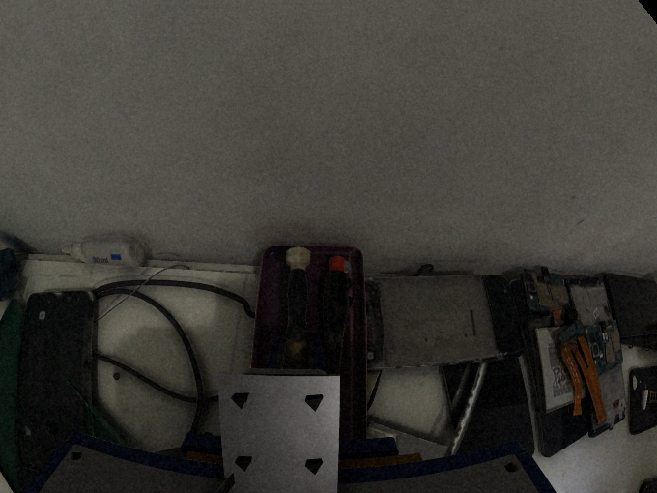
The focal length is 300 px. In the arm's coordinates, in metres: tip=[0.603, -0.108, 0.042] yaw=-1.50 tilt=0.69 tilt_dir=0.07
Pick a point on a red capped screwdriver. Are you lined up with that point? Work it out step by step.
Red capped screwdriver: at (334, 312)
Going straight down, the gripper lands at: (298, 357)
Gap right in the picture ≈ 0.023 m
Gap up in the picture ≈ 0.025 m
Picture right, in the arm's axes = (cos(yaw), sin(yaw)) = (cos(-1.50), sin(-1.50)) = (0.071, -0.997)
Picture up, in the arm's axes = (-sin(yaw), cos(yaw)) = (0.997, 0.071)
Move = gap right × picture right + gap up × picture up = 0.023 × (0.071, -0.997) + 0.025 × (0.997, 0.071) = (0.027, -0.021) m
New position = tip + move = (0.603, -0.108) + (0.027, -0.021) = (0.630, -0.129) m
Length of the move = √(0.027² + (-0.021)²) = 0.034 m
Lined up (within 0.02 m)? 0.034 ≥ 0.02, so no
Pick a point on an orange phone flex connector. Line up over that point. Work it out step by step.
Orange phone flex connector: at (576, 328)
Going straight down, the gripper lands at: (298, 357)
Gap right in the picture ≈ 0.248 m
Gap up in the picture ≈ 0.004 m
Picture right, in the arm's axes = (cos(yaw), sin(yaw)) = (cos(-1.50), sin(-1.50)) = (0.071, -0.997)
Picture up, in the arm's axes = (-sin(yaw), cos(yaw)) = (0.997, 0.071)
Move = gap right × picture right + gap up × picture up = 0.248 × (0.071, -0.997) + 0.004 × (0.997, 0.071) = (0.022, -0.247) m
New position = tip + move = (0.603, -0.108) + (0.022, -0.247) = (0.625, -0.355) m
Length of the move = √(0.022² + (-0.247)²) = 0.248 m
Lined up before the move (within 0.02 m)? 0.248 ≥ 0.02, so no
